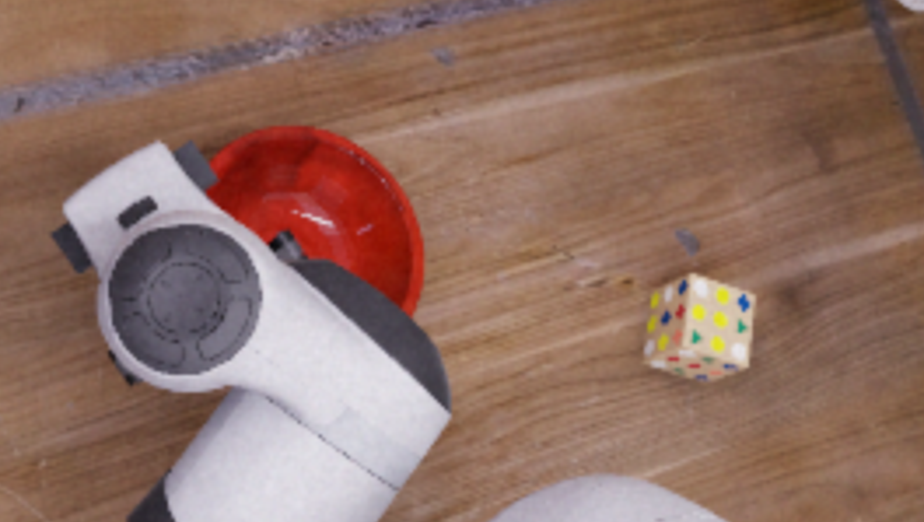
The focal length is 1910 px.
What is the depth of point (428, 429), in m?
0.916
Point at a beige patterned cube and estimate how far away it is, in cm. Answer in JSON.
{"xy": [705, 334], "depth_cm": 135.8}
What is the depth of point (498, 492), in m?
1.302
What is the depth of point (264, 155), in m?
1.245
